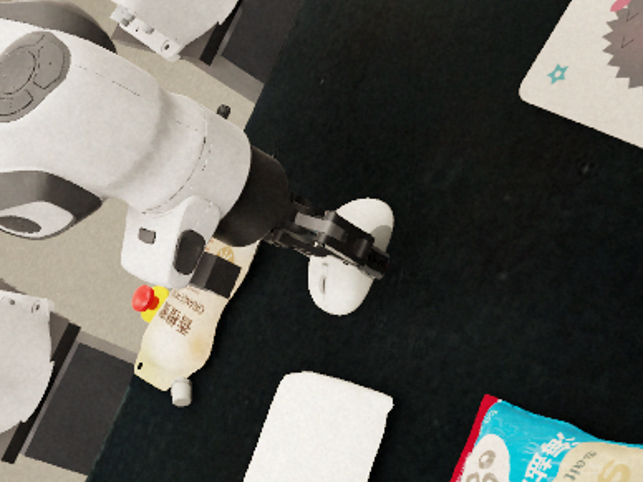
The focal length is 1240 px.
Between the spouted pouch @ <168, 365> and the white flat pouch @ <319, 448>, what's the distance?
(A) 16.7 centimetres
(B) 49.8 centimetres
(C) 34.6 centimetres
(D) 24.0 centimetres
(D)
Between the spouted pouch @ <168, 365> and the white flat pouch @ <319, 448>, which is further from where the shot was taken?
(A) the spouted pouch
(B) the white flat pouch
(A)
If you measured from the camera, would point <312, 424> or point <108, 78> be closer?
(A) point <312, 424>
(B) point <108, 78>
(B)
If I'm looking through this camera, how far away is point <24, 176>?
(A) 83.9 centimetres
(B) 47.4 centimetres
(A)
